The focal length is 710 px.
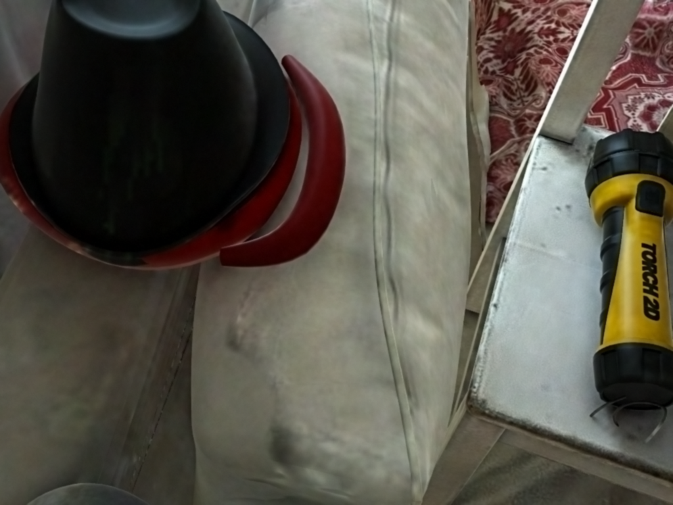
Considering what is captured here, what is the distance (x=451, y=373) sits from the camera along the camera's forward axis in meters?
0.45

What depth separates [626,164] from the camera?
1.664 feet

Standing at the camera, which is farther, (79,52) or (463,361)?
(463,361)

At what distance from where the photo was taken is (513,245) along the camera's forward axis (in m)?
0.54

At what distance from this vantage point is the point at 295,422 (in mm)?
358

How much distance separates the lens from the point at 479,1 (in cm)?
94.2

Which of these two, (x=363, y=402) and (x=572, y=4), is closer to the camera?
(x=363, y=402)

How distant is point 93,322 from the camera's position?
434 millimetres

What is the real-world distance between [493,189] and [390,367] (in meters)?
0.51

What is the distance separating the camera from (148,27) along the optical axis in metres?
0.36

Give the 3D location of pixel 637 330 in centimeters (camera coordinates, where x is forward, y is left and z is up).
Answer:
(44.6, -19.0, -4.9)

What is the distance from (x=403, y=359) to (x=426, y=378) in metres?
0.02

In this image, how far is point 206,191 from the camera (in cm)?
38.7

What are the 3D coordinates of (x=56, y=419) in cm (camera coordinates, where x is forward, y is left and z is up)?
(40.0, 15.8, -9.5)

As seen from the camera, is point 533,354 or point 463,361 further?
point 463,361

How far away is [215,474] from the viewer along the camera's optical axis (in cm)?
40.0

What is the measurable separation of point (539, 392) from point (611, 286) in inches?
3.41

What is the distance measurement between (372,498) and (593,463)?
217 millimetres

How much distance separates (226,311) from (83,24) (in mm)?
170

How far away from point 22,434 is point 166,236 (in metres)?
0.14

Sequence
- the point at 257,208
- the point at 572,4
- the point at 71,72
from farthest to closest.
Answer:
the point at 572,4 > the point at 257,208 > the point at 71,72

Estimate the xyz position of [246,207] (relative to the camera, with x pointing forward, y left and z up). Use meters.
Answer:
(0.408, 0.052, 0.026)

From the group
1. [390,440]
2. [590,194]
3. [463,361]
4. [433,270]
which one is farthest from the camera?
[463,361]
